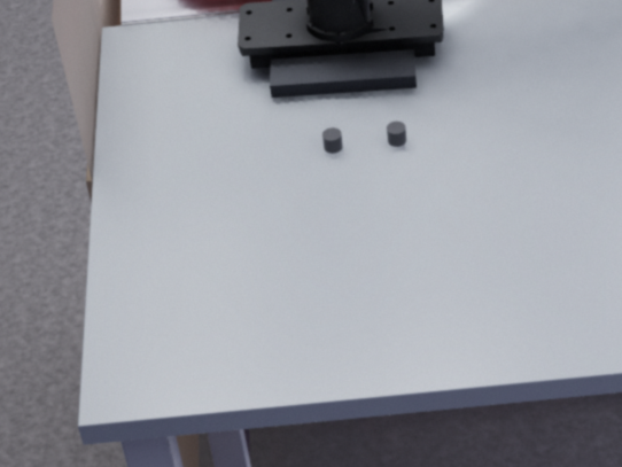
camera-to-point at (363, 71) distance: 5.9 ft
the point at (317, 17) observed depth: 5.9 ft
range to the point at (396, 87): 5.9 ft
the point at (282, 12) depth estimate: 6.1 ft
the point at (303, 30) camera depth: 6.0 ft
distance camera to the point at (382, 78): 5.9 ft
straight-line distance the point at (317, 17) to the point at (303, 30): 0.1 ft
